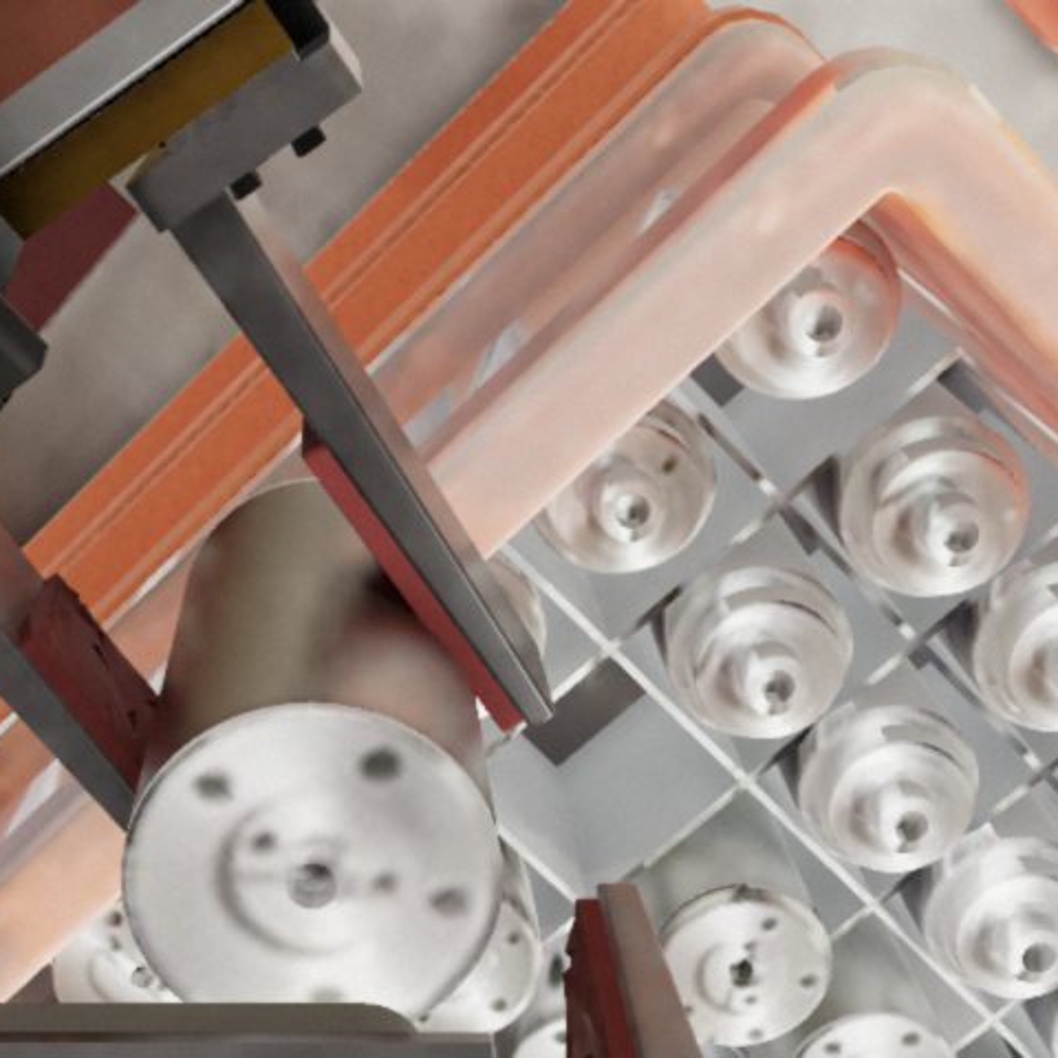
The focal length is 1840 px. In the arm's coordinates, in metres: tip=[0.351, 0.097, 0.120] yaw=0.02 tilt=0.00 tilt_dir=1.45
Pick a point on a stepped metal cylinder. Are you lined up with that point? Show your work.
Stepped metal cylinder: pixel (1019, 867)
Where the gripper would land: (273, 869)
Error right in the picture ~ 0.151 m
Error up in the picture ~ -0.104 m
Picture right, in the arm's axes = (cos(yaw), sin(yaw)) = (cos(0.02), sin(0.02)) = (1.000, 0.020)
Picture up, in the arm's axes = (-sin(yaw), cos(yaw)) = (-0.020, 1.000)
Move = error right * picture right + error up * picture up = 0.151 * (1.000, 0.020) + (-0.104) * (-0.020, 1.000) = (0.153, -0.101) m
New position = tip + move = (0.351, 0.097) + (0.153, -0.101) = (0.504, -0.004) m
Distance to move = sqrt(0.153**2 + (-0.101)**2) = 0.183 m
Lined up (within 0.02 m)? 0.183 >= 0.02, so no
